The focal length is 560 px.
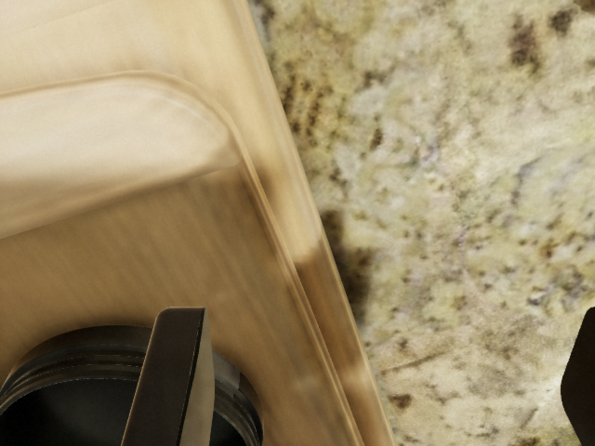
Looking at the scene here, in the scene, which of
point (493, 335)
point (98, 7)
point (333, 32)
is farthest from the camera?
point (493, 335)

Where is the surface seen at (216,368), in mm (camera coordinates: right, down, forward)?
(-28, 51, 196)

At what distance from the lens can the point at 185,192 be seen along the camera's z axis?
168 millimetres

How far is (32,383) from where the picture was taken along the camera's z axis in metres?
0.183

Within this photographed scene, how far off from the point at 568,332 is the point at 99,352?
0.642 ft

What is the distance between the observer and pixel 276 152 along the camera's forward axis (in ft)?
0.592

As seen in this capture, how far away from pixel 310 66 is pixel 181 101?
0.161ft

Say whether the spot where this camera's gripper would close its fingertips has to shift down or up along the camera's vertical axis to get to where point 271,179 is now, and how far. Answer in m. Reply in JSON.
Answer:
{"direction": "up", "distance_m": 0.032}

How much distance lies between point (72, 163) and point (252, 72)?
59 millimetres

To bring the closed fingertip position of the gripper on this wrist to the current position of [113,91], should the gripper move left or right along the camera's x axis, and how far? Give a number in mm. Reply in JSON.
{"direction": "left", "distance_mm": 65}

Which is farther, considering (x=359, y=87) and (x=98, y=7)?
(x=359, y=87)

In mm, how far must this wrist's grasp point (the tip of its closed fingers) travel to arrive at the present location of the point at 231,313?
106

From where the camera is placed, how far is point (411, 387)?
10.53 inches

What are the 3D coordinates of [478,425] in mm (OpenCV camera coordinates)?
(91, 102, 283)

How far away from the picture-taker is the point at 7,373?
210 millimetres

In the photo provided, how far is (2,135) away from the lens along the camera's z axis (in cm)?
15.7

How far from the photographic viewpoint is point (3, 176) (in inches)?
6.48

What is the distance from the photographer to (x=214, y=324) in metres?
0.198

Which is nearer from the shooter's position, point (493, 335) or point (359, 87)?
point (359, 87)

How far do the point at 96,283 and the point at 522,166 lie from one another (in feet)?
0.506

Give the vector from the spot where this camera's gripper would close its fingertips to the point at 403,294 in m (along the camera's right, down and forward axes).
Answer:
(0.029, 0.012, 0.138)

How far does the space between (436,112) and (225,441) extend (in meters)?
0.152

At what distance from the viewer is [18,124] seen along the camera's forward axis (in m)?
0.156

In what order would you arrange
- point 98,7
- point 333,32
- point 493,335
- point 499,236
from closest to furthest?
point 98,7 < point 333,32 < point 499,236 < point 493,335

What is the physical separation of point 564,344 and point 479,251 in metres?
0.071

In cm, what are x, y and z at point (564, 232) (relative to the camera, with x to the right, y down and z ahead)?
(10.4, 0.4, 21.9)

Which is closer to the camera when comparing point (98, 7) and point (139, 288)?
point (98, 7)
